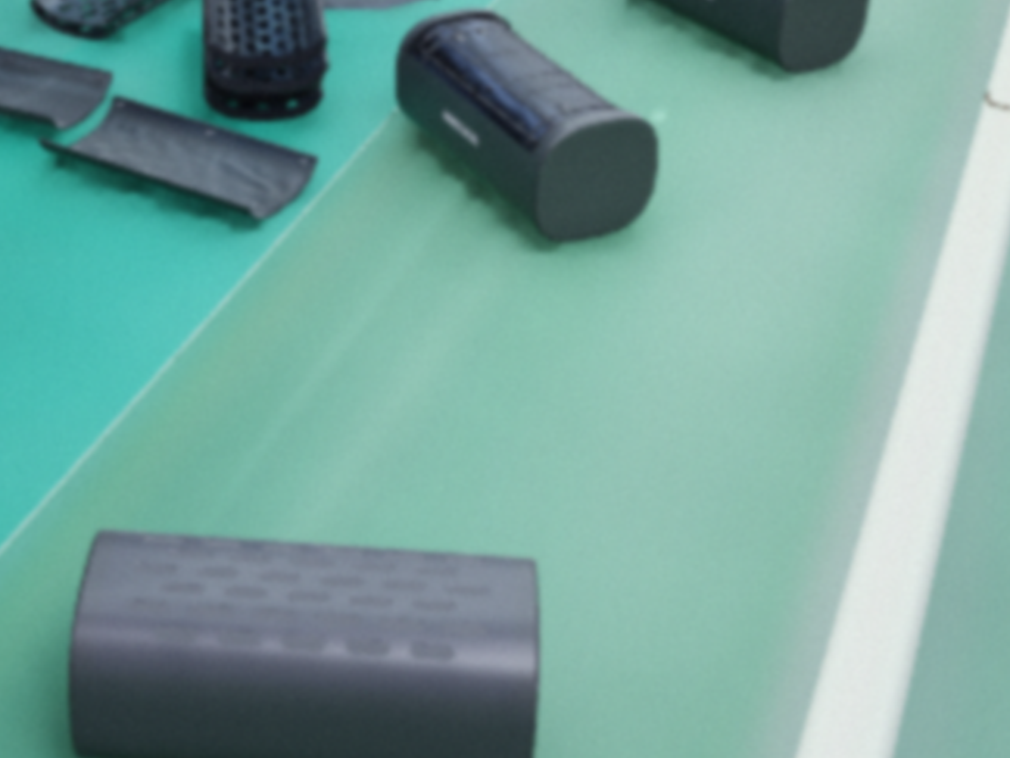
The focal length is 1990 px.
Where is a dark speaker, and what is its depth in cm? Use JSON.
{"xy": [213, 662], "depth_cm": 86.0}
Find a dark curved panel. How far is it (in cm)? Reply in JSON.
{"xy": [232, 176], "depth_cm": 141.9}
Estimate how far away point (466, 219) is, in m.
1.375
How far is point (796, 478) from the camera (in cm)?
111.1
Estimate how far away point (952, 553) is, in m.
1.053
